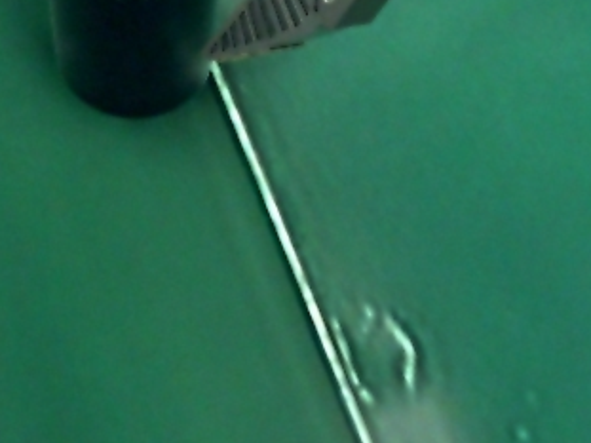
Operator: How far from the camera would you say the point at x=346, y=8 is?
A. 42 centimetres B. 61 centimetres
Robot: A
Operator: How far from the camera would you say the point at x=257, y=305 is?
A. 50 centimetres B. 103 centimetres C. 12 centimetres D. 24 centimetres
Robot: A
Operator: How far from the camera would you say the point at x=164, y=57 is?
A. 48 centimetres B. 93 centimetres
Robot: A
